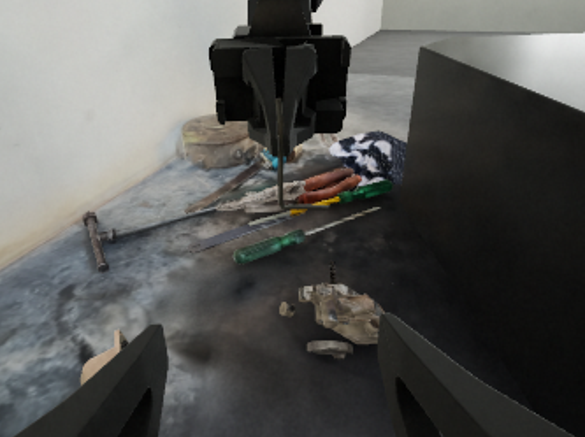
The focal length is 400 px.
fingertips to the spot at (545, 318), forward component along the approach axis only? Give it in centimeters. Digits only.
12.4
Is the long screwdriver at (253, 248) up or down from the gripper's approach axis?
down
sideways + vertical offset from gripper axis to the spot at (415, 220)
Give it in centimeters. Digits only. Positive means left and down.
[-18.9, 16.6]
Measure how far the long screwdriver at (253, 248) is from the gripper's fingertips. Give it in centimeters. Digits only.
40.2
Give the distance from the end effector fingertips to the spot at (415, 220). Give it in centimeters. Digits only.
43.2
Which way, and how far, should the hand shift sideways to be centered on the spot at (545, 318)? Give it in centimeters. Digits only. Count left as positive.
-18.9
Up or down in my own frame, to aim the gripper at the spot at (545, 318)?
down
